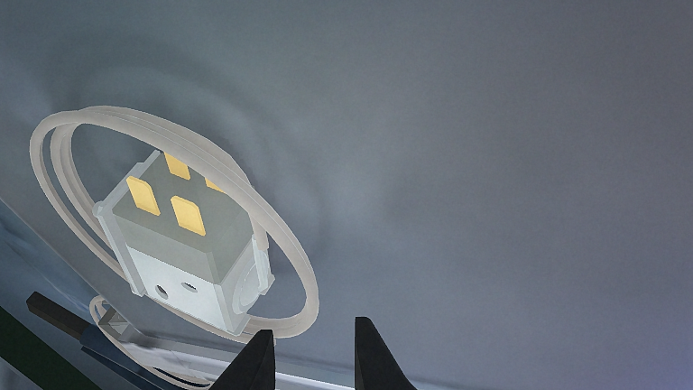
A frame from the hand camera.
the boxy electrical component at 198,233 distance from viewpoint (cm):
15.7
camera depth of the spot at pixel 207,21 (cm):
13.1
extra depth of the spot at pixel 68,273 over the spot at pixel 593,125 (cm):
30.0
